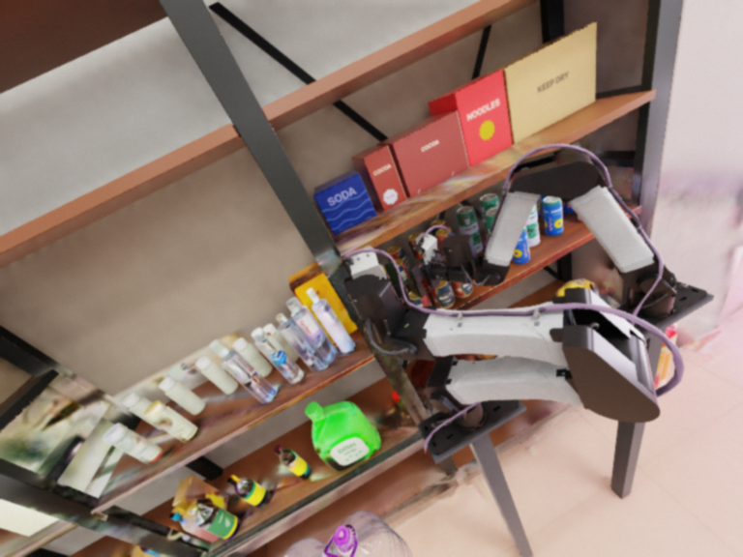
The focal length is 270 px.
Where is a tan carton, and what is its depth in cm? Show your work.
Location: (560, 71)
Edges: (534, 48), (568, 115)
Size in pixels = √((568 - 534)² + (115 - 48)²) = 75 px
True size ≈ 21.7 cm
Distance = focal length · true size / size in pixels = 270 · 21.7 / 75 = 78.1 cm
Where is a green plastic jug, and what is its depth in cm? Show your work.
Location: (336, 425)
Edges: (316, 451), (366, 418)
Size in pixels = √((366 - 316)² + (451 - 418)²) = 60 px
True size ≈ 21.8 cm
Distance = focal length · true size / size in pixels = 270 · 21.8 / 60 = 98.1 cm
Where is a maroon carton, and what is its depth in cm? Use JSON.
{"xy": [413, 153], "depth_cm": 74.4}
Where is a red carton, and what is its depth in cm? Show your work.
Location: (485, 131)
Edges: (462, 85), (497, 153)
Size in pixels = √((497 - 462)² + (153 - 85)²) = 76 px
True size ≈ 21.3 cm
Distance = focal length · true size / size in pixels = 270 · 21.3 / 76 = 75.7 cm
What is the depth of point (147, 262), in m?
0.86
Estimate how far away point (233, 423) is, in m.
0.84
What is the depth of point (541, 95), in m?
0.77
